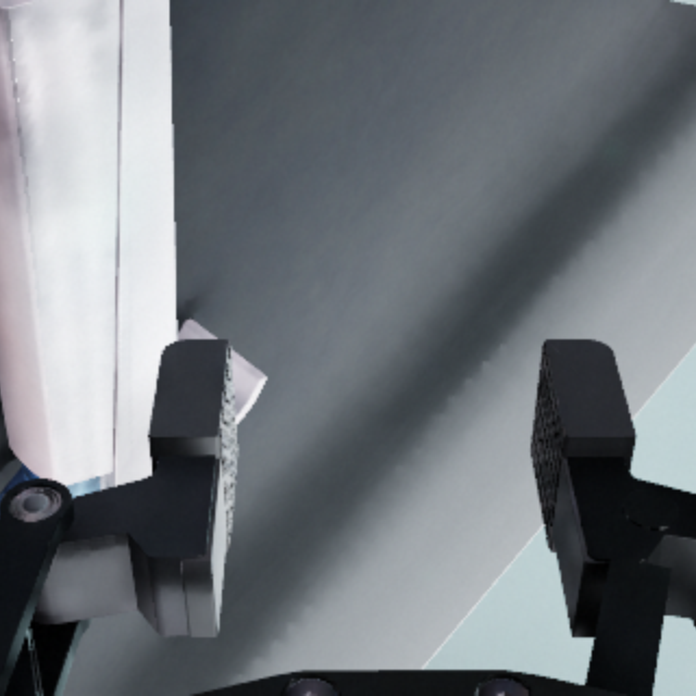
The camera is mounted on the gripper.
Query: need to line the fingers up with pixel 266,549, which way, left or right?
Result: left
Query: Guess how far pixel 244,151 is from the lens. I need it in cm. Leave out the unit.
Result: 24
Query: Depth reading at pixel 266,549 in cm? Leave out the unit.
Result: 39
Query: So if I just push forward from here, do I pass within 5 cm of pixel 244,151? True or false?
Result: true
